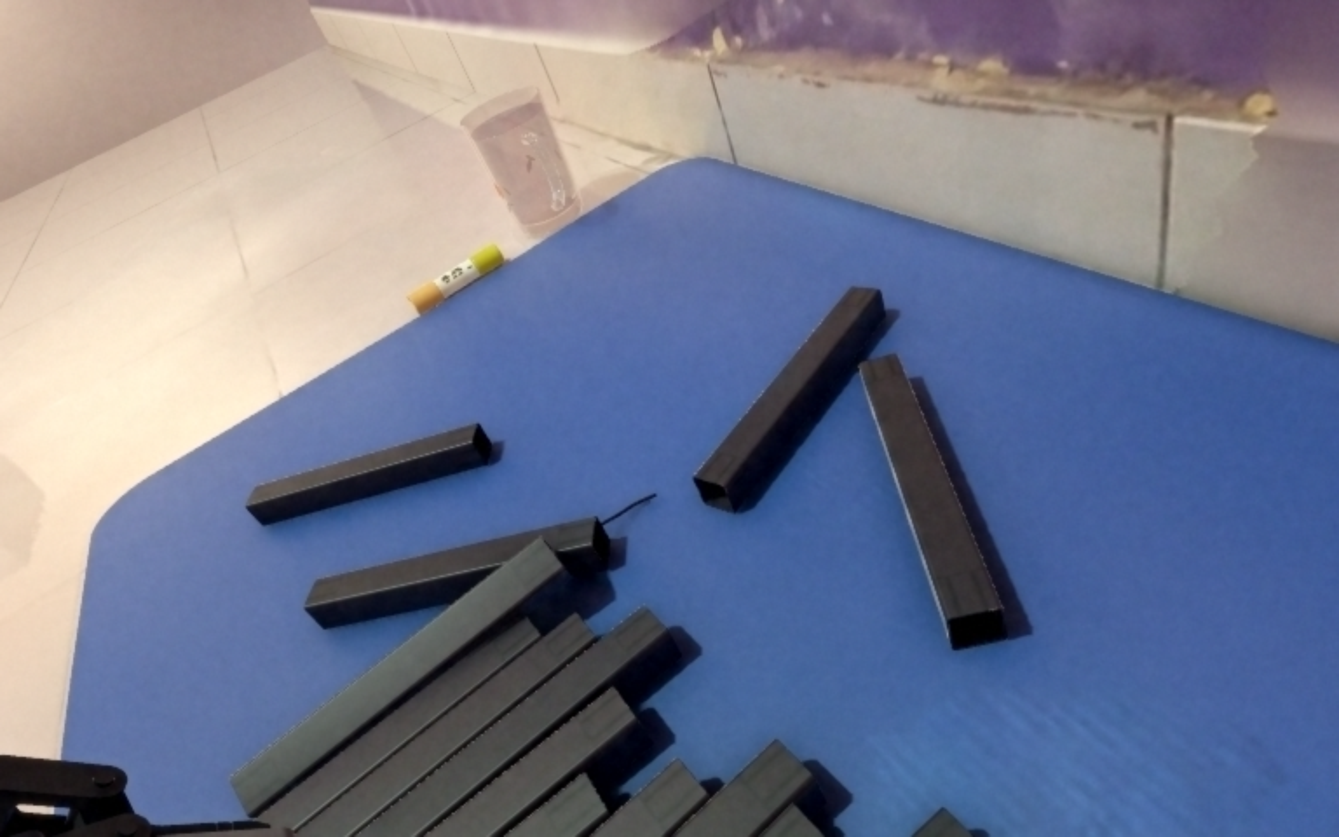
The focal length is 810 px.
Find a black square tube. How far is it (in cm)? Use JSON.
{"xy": [900, 410], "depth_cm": 39.7}
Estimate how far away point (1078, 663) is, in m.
0.297
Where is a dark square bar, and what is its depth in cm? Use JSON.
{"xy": [365, 755], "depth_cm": 34.8}
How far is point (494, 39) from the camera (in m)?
1.114
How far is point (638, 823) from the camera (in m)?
0.284
